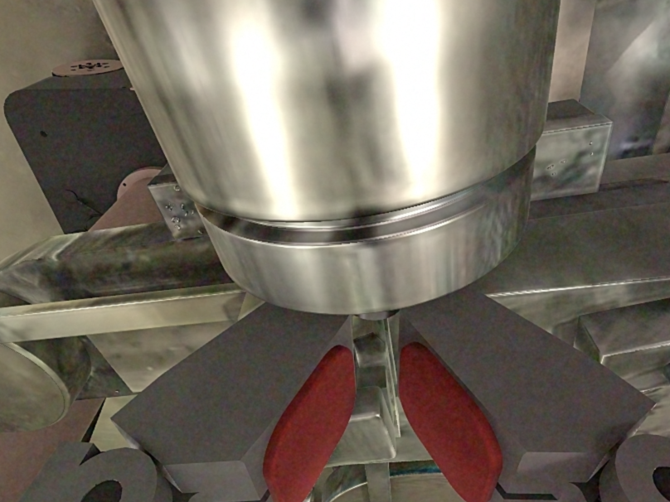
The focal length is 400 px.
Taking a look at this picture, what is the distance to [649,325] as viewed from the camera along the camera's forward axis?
0.123m

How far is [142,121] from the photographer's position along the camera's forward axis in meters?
0.774

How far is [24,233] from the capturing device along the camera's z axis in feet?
4.160

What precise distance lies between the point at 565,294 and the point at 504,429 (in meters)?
0.079

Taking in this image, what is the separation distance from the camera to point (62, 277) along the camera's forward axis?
21.4 cm

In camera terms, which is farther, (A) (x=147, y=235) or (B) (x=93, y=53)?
(B) (x=93, y=53)

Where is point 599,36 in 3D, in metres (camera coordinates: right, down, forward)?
(0.178, -0.144, 0.258)

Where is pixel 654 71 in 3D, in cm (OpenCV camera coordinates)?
(22.5, -12.6, 26.8)

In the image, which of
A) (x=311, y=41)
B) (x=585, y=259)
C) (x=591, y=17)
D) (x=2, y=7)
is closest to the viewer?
(x=311, y=41)

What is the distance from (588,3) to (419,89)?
0.290m

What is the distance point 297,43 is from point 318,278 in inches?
1.31

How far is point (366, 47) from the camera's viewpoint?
0.136ft

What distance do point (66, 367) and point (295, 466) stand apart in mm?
203

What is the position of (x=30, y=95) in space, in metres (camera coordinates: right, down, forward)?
(-0.543, -0.280, 0.756)

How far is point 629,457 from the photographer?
6.1 cm

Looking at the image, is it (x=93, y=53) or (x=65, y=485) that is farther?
(x=93, y=53)

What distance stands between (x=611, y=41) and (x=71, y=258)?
1.148ft

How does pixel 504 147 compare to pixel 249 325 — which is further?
pixel 249 325

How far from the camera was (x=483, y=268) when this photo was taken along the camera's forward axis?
6.7 cm

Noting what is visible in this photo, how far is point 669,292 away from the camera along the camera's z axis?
12.6cm

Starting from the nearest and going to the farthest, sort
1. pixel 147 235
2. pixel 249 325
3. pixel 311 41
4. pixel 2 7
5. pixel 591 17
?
pixel 311 41 < pixel 249 325 < pixel 147 235 < pixel 591 17 < pixel 2 7

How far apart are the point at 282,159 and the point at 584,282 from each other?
12.0 centimetres

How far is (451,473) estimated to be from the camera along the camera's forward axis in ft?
0.289
